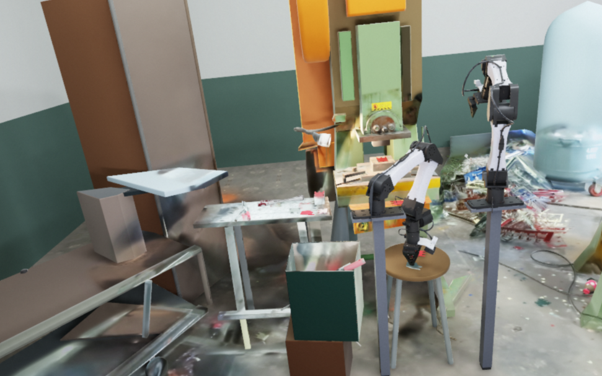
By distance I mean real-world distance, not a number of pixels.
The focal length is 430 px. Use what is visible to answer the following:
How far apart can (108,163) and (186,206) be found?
1.634ft

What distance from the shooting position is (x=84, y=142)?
8.331ft

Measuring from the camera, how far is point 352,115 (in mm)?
2222

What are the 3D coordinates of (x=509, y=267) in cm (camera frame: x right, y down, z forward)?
(131.1, 50.2, 268.0)

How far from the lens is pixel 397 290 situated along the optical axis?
75.09 inches

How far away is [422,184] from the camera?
5.837ft

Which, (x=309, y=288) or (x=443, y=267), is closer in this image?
(x=309, y=288)

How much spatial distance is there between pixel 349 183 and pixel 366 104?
387 millimetres

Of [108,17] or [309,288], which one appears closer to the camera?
[309,288]

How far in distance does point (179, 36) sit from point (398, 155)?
1391 millimetres

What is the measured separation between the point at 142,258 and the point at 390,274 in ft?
4.113

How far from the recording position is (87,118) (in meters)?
2.444

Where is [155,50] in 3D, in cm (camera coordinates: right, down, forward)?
(-76.8, -72.9, 229.1)

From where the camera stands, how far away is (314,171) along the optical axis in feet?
8.506

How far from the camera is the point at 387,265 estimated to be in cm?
193.1

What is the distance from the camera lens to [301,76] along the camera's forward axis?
2359mm
